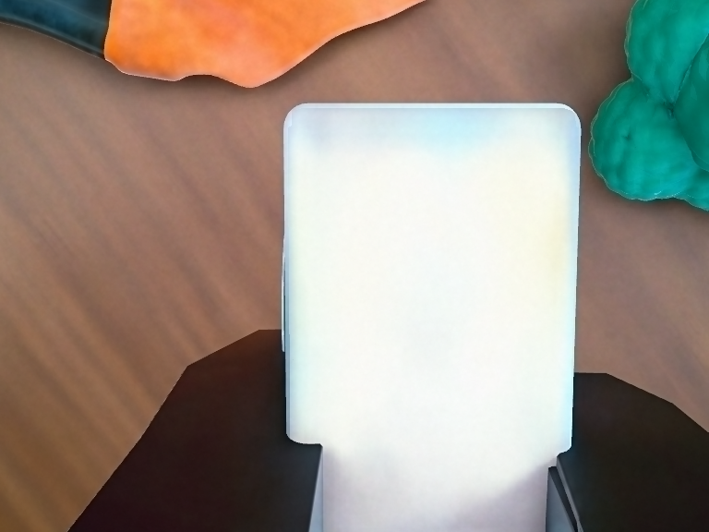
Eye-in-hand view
Between the spot at (77, 309) and the spot at (358, 521), the greater distance from the camera belongs to the spot at (77, 309).
The distance between the lens and the spot at (63, 515) is 15 cm.
From the spot at (358, 521) to the spot at (217, 163) it is 9 cm.
